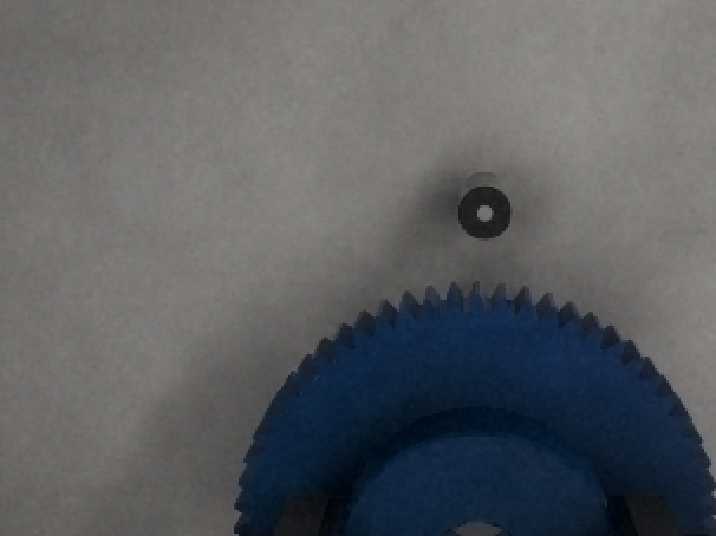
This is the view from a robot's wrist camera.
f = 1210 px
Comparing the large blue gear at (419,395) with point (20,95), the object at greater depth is point (20,95).
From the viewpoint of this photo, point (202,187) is 20 centimeters away.
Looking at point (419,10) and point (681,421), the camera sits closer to point (681,421).
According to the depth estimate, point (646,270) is 19 centimeters from the camera.
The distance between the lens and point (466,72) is 19 centimeters.
